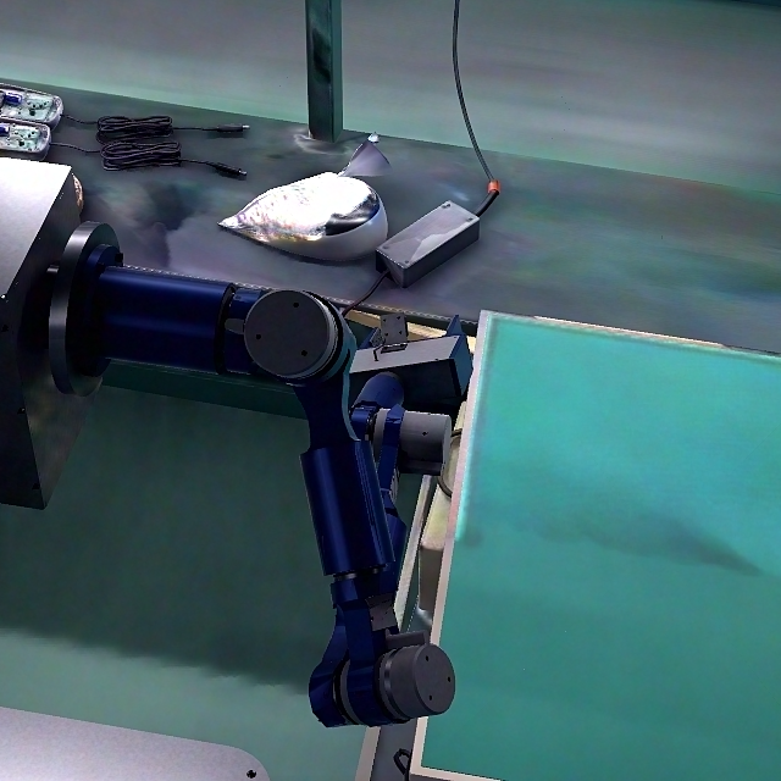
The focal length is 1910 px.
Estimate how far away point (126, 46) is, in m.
3.01
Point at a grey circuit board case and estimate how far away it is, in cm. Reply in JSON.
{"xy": [48, 106], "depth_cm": 284.5}
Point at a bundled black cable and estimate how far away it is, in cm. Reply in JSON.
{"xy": [156, 128], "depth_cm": 281.4}
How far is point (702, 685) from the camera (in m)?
2.06
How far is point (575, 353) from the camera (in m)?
2.43
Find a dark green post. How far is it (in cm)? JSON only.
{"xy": [321, 92], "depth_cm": 275.5}
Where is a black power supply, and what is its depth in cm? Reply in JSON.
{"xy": [464, 226], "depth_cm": 261.9}
